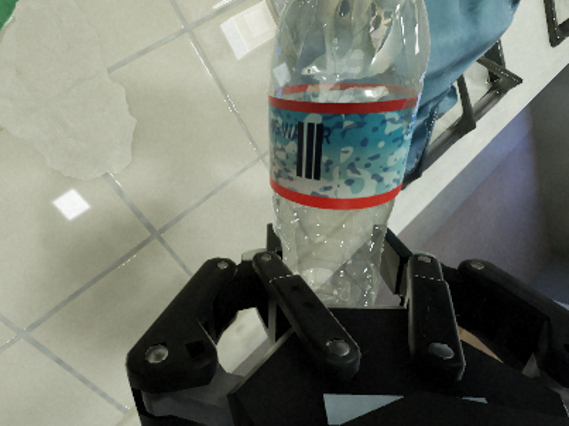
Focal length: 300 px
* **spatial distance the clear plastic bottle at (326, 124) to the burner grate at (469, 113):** 35.5 cm
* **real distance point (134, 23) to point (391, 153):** 20.1 cm
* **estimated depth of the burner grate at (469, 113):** 38.0 cm
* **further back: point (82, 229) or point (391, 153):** Point (82, 229)
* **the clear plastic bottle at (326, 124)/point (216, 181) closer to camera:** The clear plastic bottle at (326, 124)
